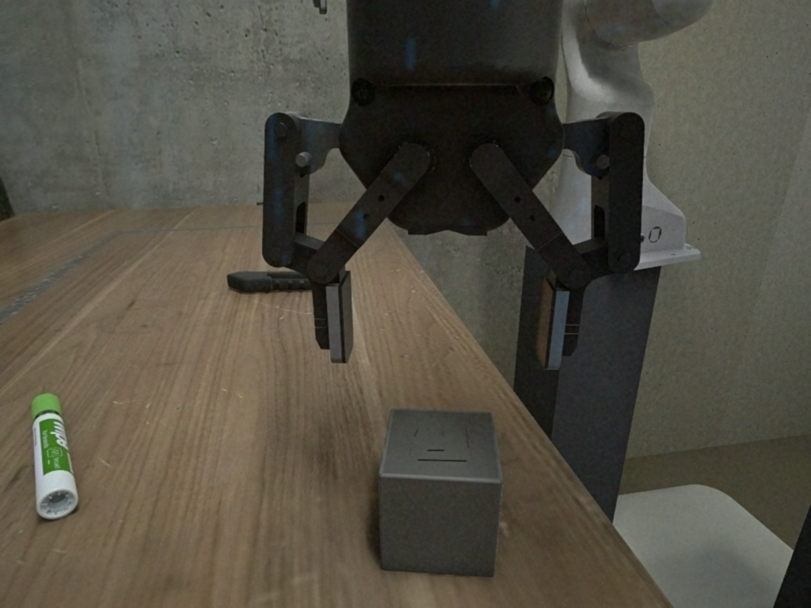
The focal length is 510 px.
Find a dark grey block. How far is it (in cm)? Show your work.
Location: (416, 488)
Edge pixels: (435, 573), (444, 410)
Size in the image = sqrt((444 - 435)^2 + (573 - 410)^2) = 163 px
Physical size: about 7.5 cm
Depth = focal length * physical size / size in the image = 510 * 7.5 / 163 = 23.5 cm
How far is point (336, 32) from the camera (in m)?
1.041
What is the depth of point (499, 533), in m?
0.260
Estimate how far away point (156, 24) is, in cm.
97.9
